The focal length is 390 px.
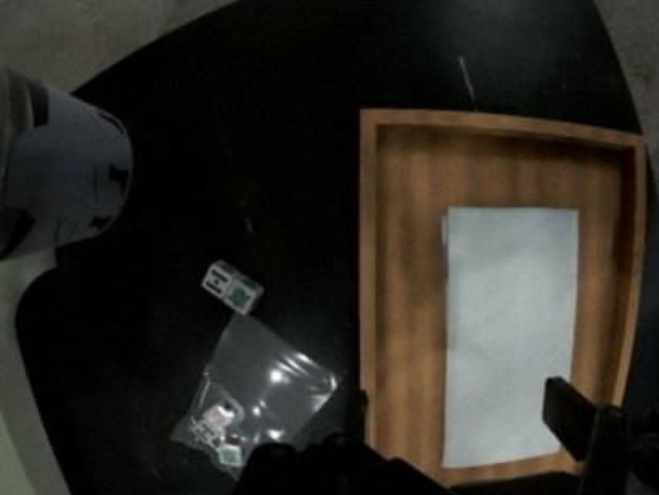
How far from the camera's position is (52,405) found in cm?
27.5

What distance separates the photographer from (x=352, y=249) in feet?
0.752

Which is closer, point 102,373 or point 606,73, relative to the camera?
point 606,73

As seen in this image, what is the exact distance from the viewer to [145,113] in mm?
241

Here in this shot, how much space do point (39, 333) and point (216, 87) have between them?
0.245 metres

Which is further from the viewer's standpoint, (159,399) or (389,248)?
(159,399)

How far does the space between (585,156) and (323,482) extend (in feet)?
0.729

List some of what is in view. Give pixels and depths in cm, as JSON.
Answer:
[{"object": "wooden tray wall", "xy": [561, 134], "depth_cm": 18.4}, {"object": "clear packet", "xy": [246, 372], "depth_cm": 23.0}, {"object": "white paper", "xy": [497, 317], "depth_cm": 20.7}]

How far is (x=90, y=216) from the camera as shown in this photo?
0.156m

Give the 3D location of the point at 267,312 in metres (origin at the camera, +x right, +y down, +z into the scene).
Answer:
(-0.038, 0.039, 0.239)

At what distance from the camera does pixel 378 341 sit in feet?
0.732

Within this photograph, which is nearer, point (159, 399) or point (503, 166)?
point (503, 166)

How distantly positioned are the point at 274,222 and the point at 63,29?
2.839 ft

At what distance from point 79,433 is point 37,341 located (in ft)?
0.282

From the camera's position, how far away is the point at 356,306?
232 millimetres

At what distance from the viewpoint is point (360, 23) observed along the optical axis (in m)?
0.218

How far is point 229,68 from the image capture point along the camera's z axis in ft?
0.757

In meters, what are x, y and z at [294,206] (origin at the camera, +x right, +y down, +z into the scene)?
(-0.020, -0.024, 0.232)
